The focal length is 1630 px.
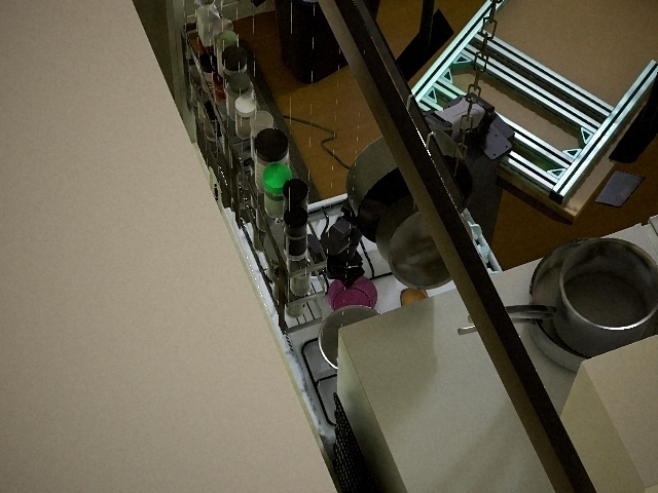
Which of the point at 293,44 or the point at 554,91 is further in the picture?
the point at 293,44

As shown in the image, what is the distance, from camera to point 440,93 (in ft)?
14.28

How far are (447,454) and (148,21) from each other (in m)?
1.14

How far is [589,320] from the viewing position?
294.5cm

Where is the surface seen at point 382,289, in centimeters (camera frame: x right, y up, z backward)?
(13.1, -10.3, -396.4)

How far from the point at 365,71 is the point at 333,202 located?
2.00 m

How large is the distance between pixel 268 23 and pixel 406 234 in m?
2.46

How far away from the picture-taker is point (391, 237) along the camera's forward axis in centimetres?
302.4

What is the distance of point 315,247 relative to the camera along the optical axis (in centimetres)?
380.5

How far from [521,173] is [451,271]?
7.485 ft

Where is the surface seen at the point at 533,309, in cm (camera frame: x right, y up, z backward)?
(37.3, -11.6, -298.6)

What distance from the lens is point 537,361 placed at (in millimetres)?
3081

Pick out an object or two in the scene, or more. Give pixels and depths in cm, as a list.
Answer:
- container (293, 249): 312.2 cm

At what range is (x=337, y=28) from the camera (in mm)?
2143

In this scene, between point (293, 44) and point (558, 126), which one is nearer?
point (558, 126)

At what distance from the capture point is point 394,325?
10.217 feet

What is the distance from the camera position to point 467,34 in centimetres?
443.5

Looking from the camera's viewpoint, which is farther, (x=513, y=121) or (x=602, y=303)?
(x=513, y=121)
